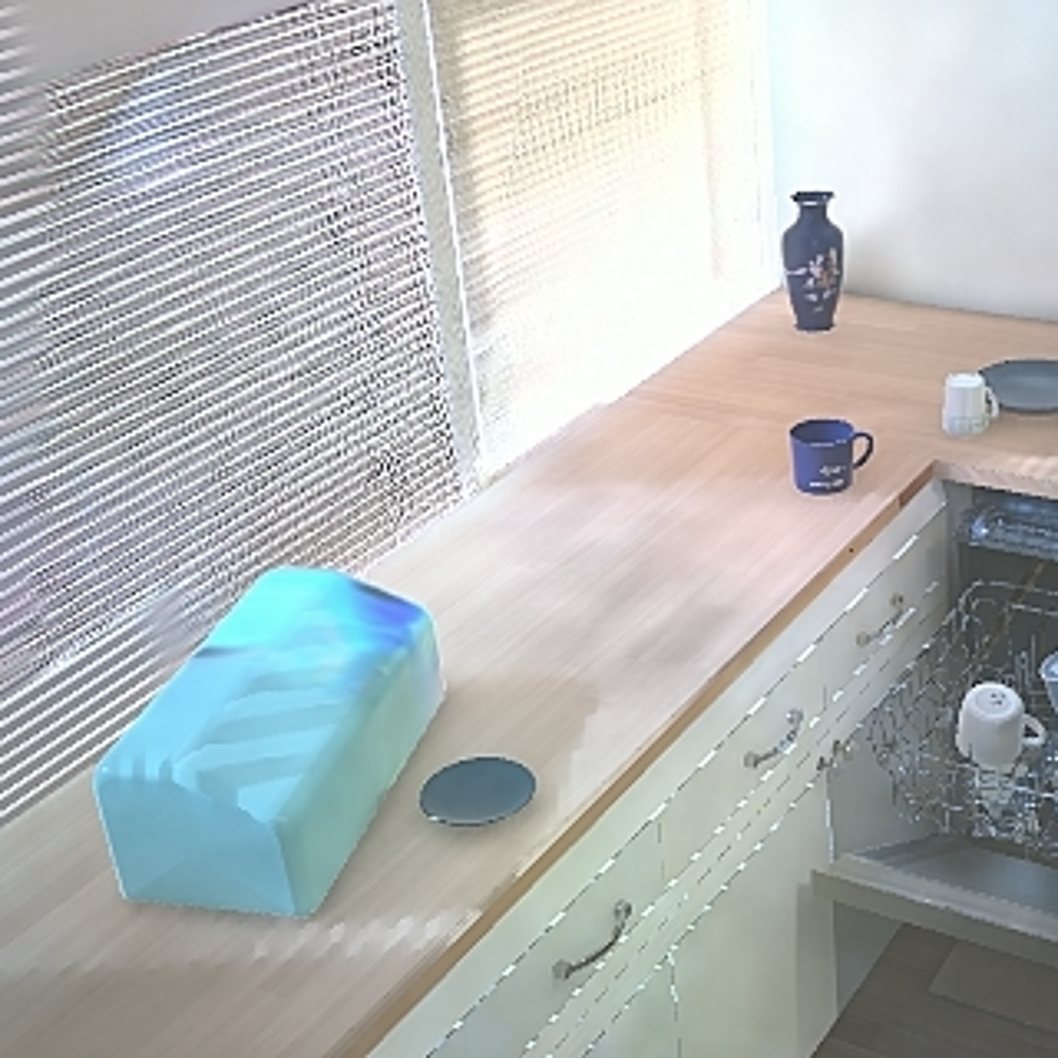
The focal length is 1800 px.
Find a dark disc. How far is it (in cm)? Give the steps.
Pixel: (444, 791)
Endpoints: (419, 791), (535, 791)
Size in the image = 535 - 419 = 116 px
Actual size ≈ 13.6 cm
Depth = focal length · actual size / size in the image = 1800 · 13.6 / 116 = 211.0 cm
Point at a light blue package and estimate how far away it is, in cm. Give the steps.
Pixel: (180, 791)
Endpoints: (165, 686), (376, 812)
Size in the image = √((376 - 165)² + (812 - 686)²) = 246 px
Actual size ≈ 27.5 cm
Depth = focal length · actual size / size in the image = 1800 · 27.5 / 246 = 201.2 cm
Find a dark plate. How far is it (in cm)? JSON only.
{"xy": [1016, 378], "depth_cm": 310.9}
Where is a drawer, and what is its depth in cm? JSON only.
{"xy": [795, 712], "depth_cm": 251.4}
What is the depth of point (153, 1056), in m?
1.748
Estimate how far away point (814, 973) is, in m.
2.778
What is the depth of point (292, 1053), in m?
1.741
